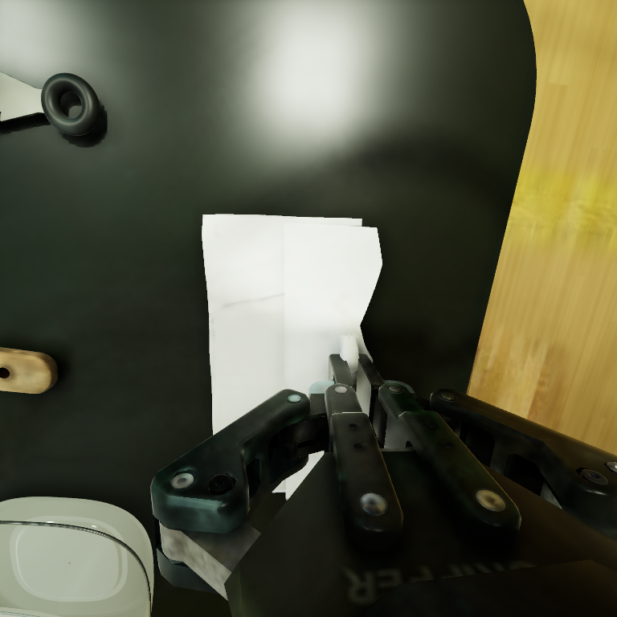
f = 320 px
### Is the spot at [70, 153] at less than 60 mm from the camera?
No

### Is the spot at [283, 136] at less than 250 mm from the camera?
Yes

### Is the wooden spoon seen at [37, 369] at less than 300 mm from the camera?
Yes

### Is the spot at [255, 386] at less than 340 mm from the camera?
Yes

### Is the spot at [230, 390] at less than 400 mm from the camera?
Yes

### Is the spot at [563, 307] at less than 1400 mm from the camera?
Yes

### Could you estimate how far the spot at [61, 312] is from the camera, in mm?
166 mm

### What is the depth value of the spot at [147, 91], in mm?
143 mm

